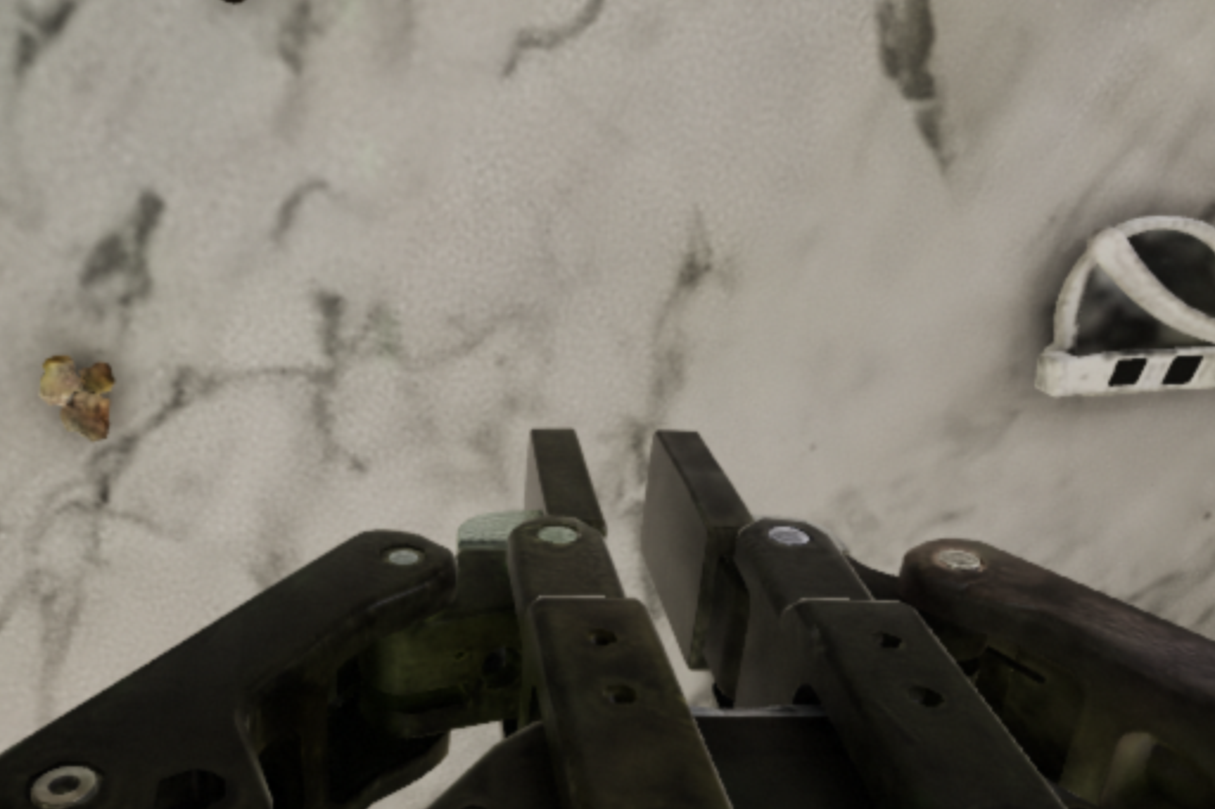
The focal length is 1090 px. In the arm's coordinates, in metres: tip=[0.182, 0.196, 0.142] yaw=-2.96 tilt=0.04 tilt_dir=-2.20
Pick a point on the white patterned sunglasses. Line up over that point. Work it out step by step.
White patterned sunglasses: pixel (1142, 335)
Where the gripper would land: (531, 339)
Gap right in the image ~ 0.150 m
Gap up in the image ~ 0.006 m
Image right, in the arm's axes = (cos(yaw), sin(yaw)) = (cos(-2.96), sin(-2.96)) = (-0.984, -0.181)
Image up, in the arm's axes = (-sin(yaw), cos(yaw)) = (0.181, -0.984)
Move = gap right * image right + gap up * image up = 0.150 * (-0.984, -0.181) + 0.006 * (0.181, -0.984) = (-0.147, -0.033) m
Goal = tip + move = (0.182, 0.196) + (-0.147, -0.033) = (0.035, 0.163) m
Length of the move = sqrt((-0.147)**2 + (-0.033)**2) = 0.151 m
Lined up to begin with (within 0.02 m)? 0.151 >= 0.02, so no
